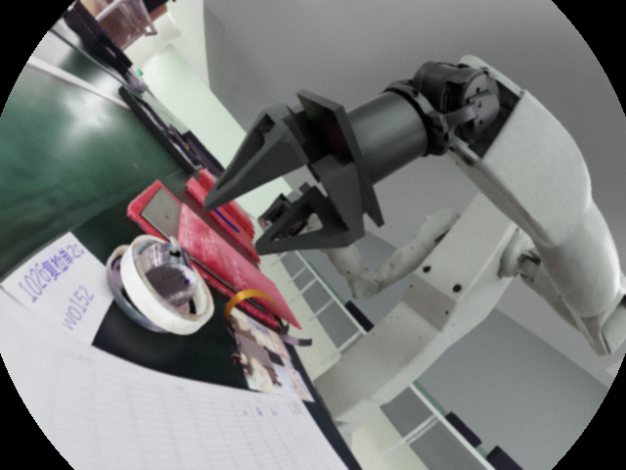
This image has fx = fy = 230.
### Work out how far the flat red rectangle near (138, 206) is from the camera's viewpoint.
Roughly 23.0 centimeters

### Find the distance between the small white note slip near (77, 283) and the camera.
Roughly 8.9 centimeters

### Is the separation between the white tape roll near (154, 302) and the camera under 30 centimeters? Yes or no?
Yes

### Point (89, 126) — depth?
Roughly 21.3 centimeters

